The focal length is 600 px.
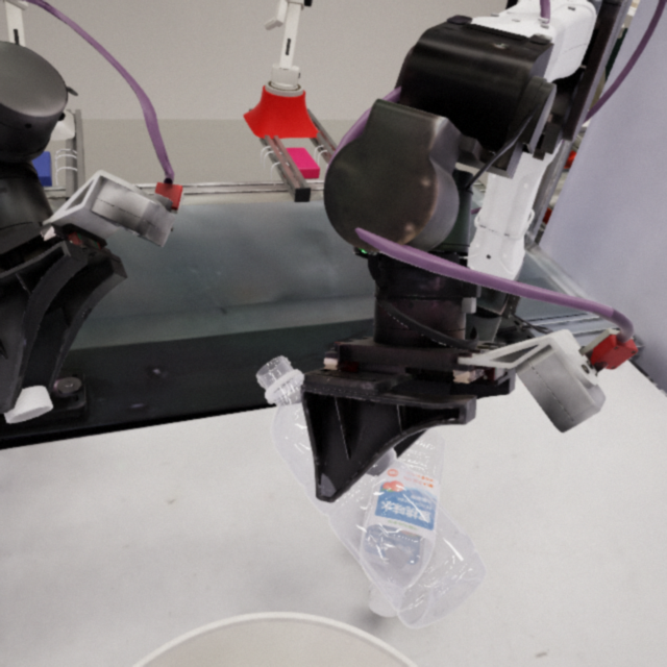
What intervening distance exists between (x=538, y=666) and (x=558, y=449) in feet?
0.899

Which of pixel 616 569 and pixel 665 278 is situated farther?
pixel 665 278

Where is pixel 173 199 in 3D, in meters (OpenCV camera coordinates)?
(-0.118, -0.099, 0.444)

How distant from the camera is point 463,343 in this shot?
0.330 meters

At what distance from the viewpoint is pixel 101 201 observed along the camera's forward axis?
392 millimetres

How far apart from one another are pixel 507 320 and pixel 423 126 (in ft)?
2.186

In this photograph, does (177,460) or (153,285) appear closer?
(177,460)

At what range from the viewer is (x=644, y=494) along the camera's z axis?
69.9 centimetres

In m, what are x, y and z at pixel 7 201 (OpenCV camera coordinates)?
(-0.222, -0.090, 0.409)

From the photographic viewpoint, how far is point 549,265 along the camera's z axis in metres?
1.089

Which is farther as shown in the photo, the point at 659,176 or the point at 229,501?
the point at 659,176

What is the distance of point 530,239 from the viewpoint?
1.132 m

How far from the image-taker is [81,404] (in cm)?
66.7

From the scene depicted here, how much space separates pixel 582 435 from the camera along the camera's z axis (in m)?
0.762

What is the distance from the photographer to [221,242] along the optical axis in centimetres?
100.4

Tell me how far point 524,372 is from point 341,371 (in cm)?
11.4

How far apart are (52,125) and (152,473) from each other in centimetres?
37.1
